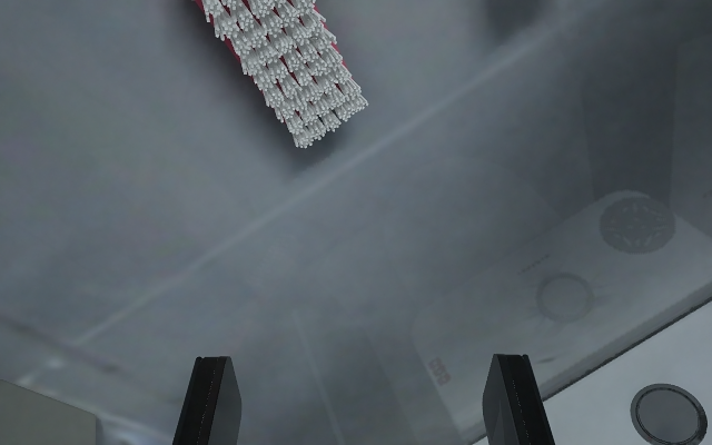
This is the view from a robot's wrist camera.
The flush button at (664, 412) lies at roughly 20.2 inches from the camera.
Ranking point (230, 396) and the pink scrub brush at (305, 45) by depth, the farther comes out as the pink scrub brush at (305, 45).
The distance from the camera to point (633, 397) is 21.0 inches.
Comparing point (582, 416) with point (502, 439), the nearer to the camera is point (502, 439).
Looking through the camera, point (575, 431) is about 21.2 inches away.
Straight-line distance, the pink scrub brush at (305, 45) to the flush button at (664, 412): 20.8 inches.
The distance between the lens and point (698, 355) is 20.9 inches.
In camera coordinates, point (183, 418) has a depth of 3.9 inches.
